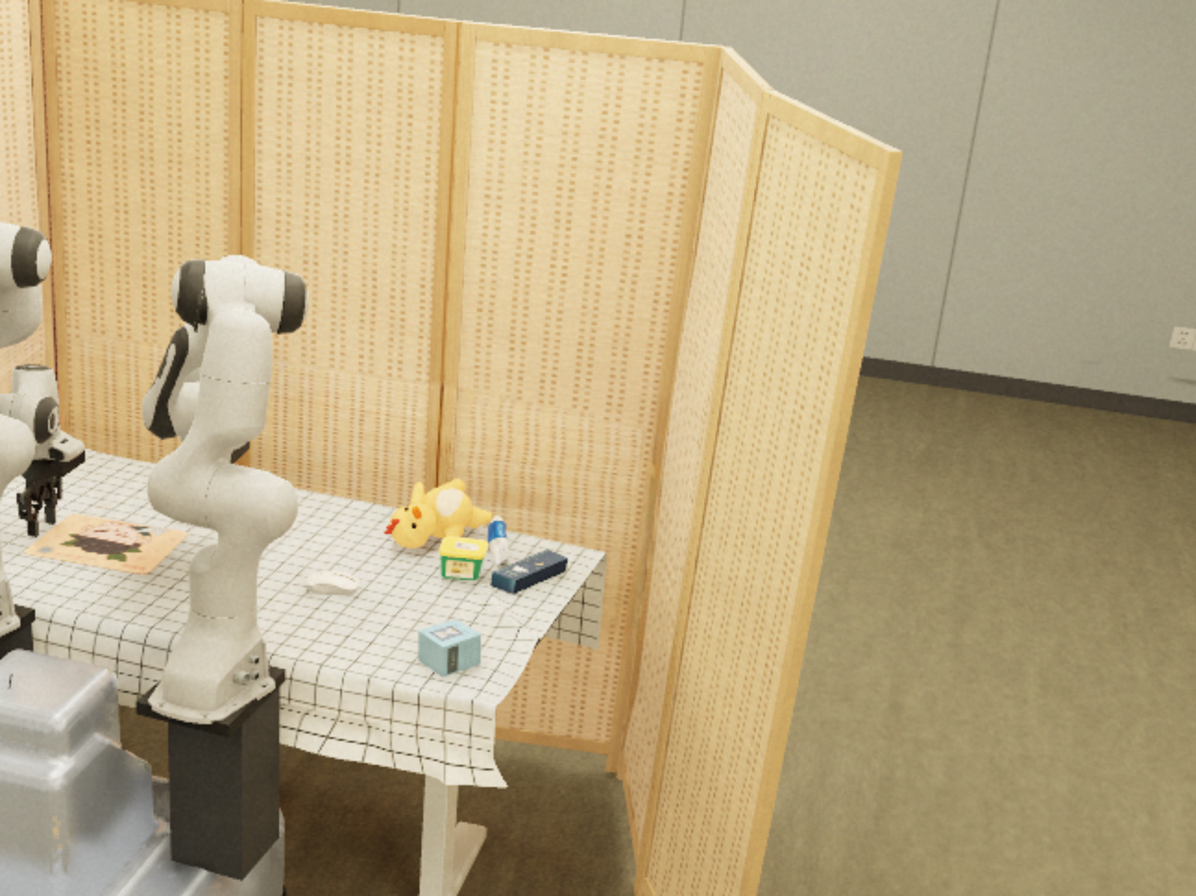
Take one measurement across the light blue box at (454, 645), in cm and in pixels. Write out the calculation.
Actual span ≈ 11.8 cm
Endpoints: (417, 658), (480, 637)
Span in pixels = √((480 − 417)² + (658 − 637)²) = 66 px
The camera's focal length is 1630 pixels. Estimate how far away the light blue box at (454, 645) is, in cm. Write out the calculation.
Depth = focal length × actual span / span in pixels = 1630 × 11.8 / 66 = 291.4 cm
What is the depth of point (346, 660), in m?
2.883
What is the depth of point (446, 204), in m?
3.481
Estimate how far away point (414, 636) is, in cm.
298.2
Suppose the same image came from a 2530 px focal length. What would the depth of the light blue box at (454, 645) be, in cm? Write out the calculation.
Depth = focal length × actual span / span in pixels = 2530 × 11.8 / 66 = 452.3 cm
